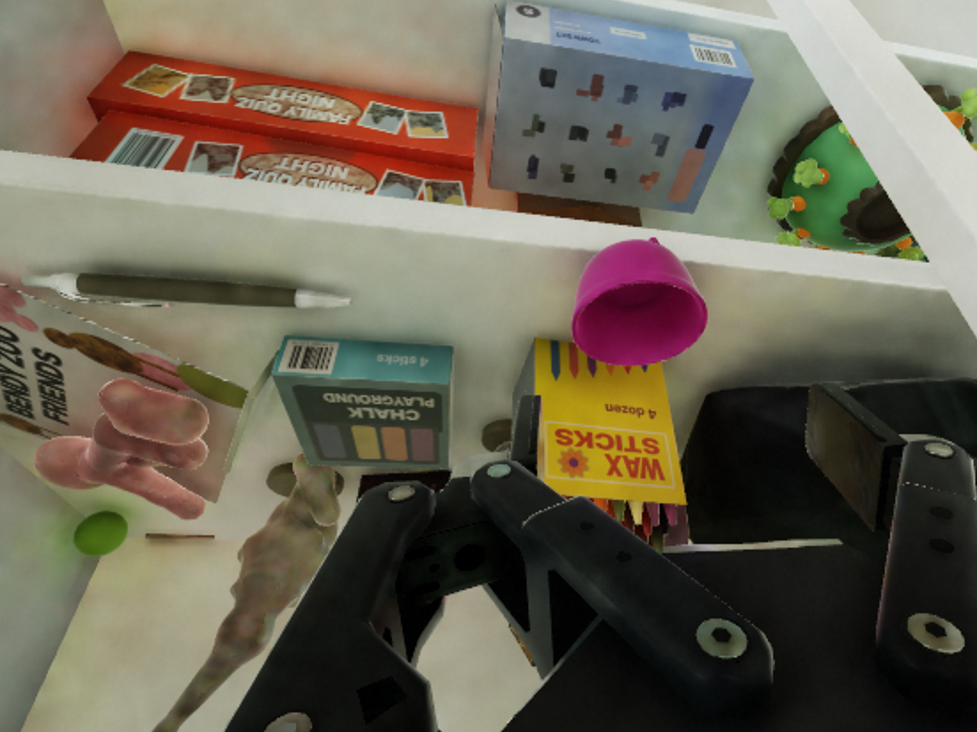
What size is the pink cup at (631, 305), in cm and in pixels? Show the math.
Physical size ≈ 5.6 cm
Endpoints: (572, 335), (691, 276)
Size in the image = √((691 − 572)² + (335 − 276)²) = 133 px
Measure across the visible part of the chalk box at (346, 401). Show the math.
Physical size ≈ 8.6 cm
Endpoints: (282, 399), (451, 405)
Size in the image = √((451 − 282)² + (405 − 399)²) = 169 px
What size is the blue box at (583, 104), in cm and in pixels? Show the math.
Physical size ≈ 19.7 cm
Endpoints: (487, 93), (733, 123)
Size in the image = √((733 − 487)² + (123 − 93)²) = 248 px
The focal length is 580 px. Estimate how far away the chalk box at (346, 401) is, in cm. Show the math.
Distance from the camera = focal length × physical size ÷ size in the image = 580 × 8.6 ÷ 169 = 29.5 cm
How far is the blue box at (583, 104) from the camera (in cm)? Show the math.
Distance from the camera = focal length × physical size ÷ size in the image = 580 × 19.7 ÷ 248 = 46.1 cm
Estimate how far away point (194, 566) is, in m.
0.504
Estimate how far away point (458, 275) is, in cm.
26.9
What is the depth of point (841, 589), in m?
0.085
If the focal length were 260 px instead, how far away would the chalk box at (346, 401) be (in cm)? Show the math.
Distance from the camera = focal length × physical size ÷ size in the image = 260 × 8.6 ÷ 169 = 13.2 cm
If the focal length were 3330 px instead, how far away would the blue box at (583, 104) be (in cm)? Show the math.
Distance from the camera = focal length × physical size ÷ size in the image = 3330 × 19.7 ÷ 248 = 264.5 cm
